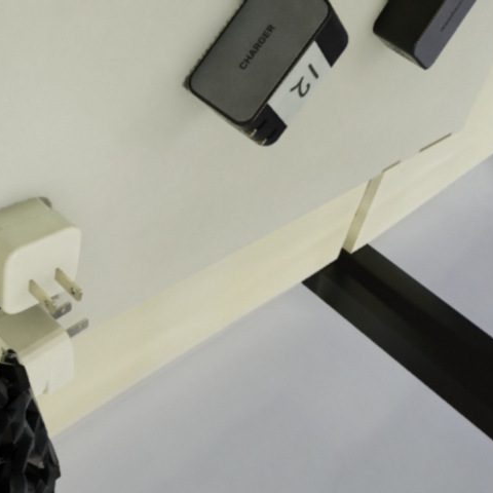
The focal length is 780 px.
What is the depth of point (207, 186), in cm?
42.1
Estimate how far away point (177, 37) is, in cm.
32.9
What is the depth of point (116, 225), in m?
0.379
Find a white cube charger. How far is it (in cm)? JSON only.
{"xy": [16, 247], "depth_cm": 29.8}
